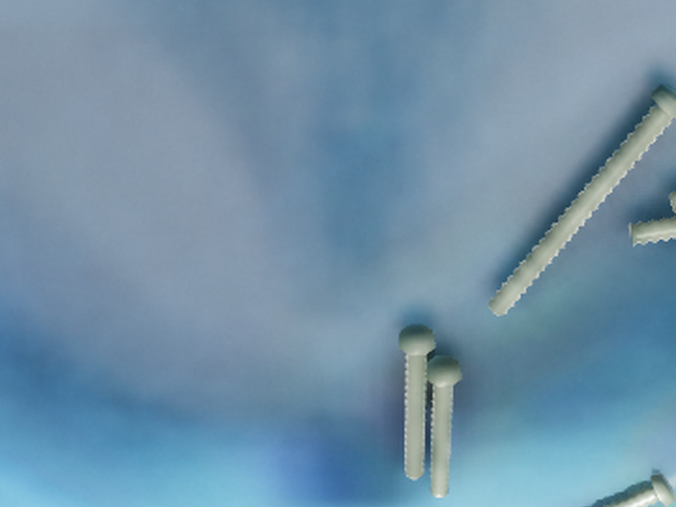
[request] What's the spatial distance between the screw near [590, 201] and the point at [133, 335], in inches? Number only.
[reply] 2.2
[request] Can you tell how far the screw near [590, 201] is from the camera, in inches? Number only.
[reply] 5.0
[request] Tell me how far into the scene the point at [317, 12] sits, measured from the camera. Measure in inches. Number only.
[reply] 4.6
